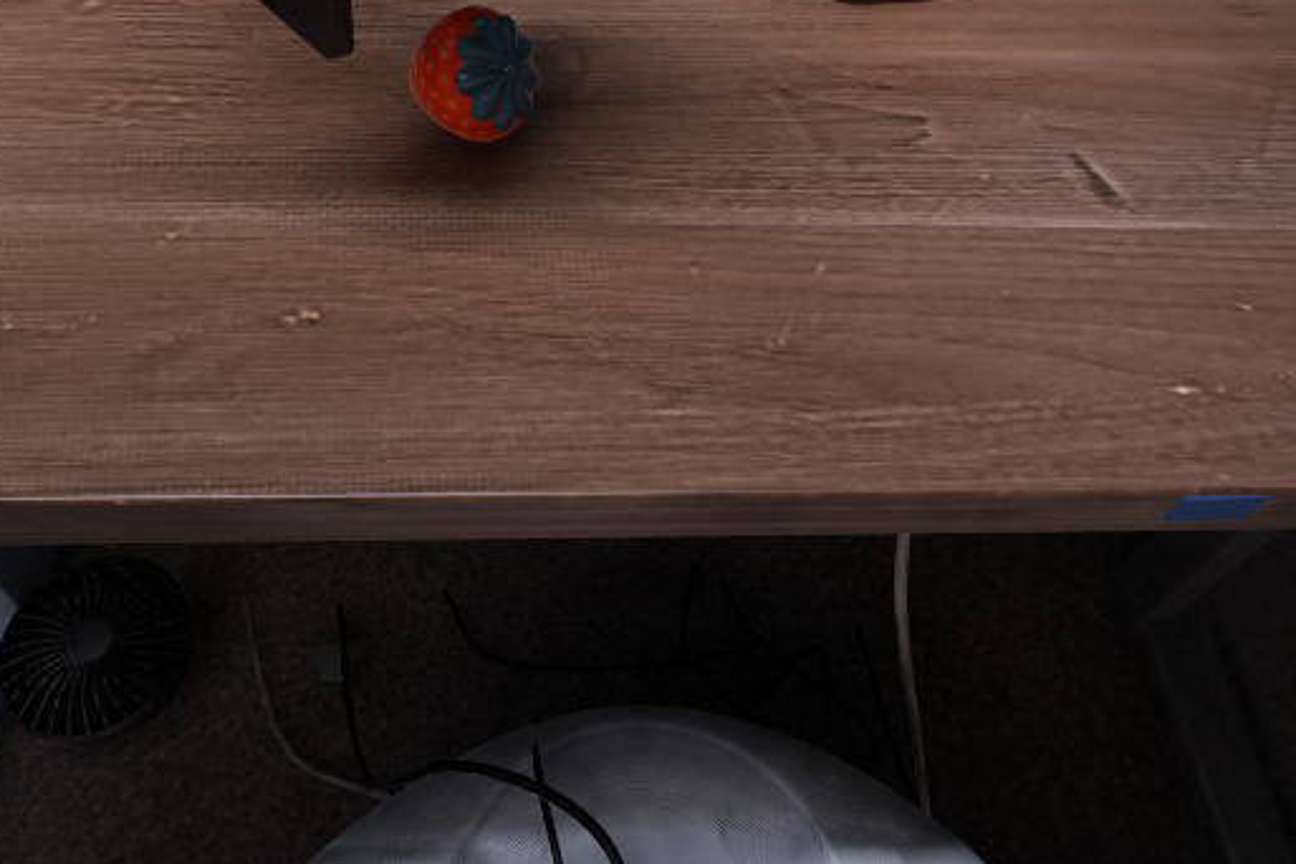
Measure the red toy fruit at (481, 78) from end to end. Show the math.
Actual span ≈ 4.5 cm
Endpoints: (430, 27), (522, 119)
Apparent span = √((522 - 430)² + (119 - 27)²) = 130 px
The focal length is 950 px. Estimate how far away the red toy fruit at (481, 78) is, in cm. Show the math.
Depth = focal length · actual span / apparent span = 950 · 4.5 / 130 = 32.9 cm
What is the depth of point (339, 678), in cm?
112.7
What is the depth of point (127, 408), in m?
0.269
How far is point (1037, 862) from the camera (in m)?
1.042
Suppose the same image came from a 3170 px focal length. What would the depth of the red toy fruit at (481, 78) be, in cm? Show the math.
Depth = focal length · actual span / apparent span = 3170 · 4.5 / 130 = 109.7 cm
